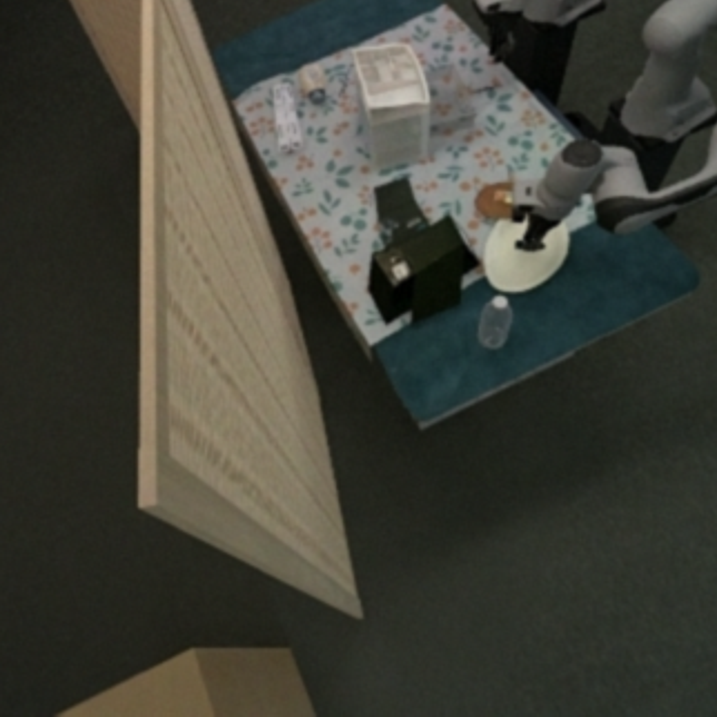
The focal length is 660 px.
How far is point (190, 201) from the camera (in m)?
0.821
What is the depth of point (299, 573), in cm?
105.5
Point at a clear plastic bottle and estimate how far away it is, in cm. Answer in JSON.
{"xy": [497, 335], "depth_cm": 145.3}
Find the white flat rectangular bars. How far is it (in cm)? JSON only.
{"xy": [288, 134], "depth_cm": 193.5}
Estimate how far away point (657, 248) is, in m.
1.562
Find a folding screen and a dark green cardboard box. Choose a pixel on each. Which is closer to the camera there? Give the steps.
Folding screen: pixel (228, 375), depth ≈ 84.7 cm
Dark green cardboard box: pixel (419, 279), depth ≈ 156.1 cm
Depths: 84.7 < 156.1
Closer: folding screen
